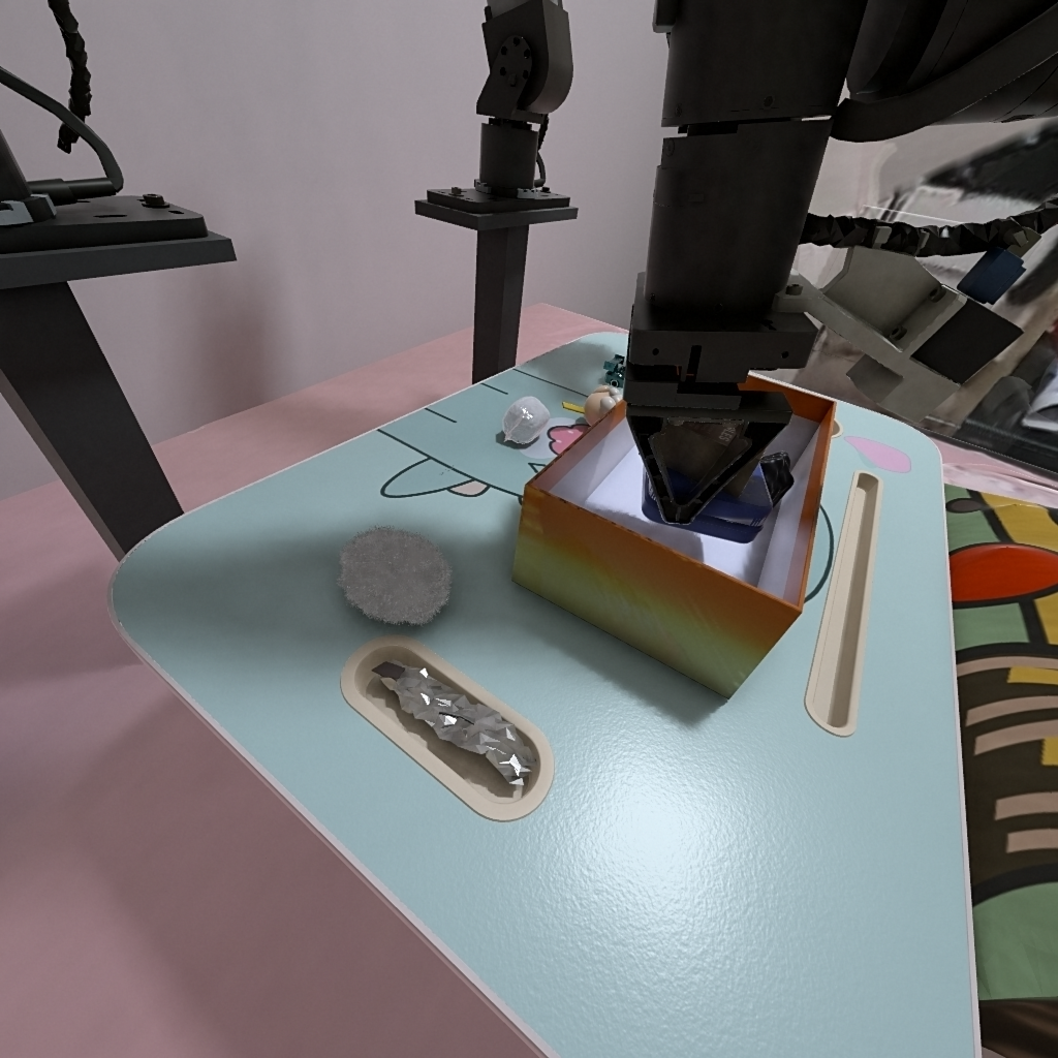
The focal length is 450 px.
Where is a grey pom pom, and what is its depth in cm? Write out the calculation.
Position in the image: (403, 588)
Edges: (338, 562), (448, 589)
Span in the image = √((448 − 338)² + (589 − 562)²) = 113 px
Actual span ≈ 5.4 cm
Distance from the camera = focal length × actual span ÷ span in the image = 450 × 5.4 ÷ 113 = 21.5 cm
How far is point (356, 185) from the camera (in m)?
0.747
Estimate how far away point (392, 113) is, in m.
0.743
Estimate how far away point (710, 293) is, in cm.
17.3
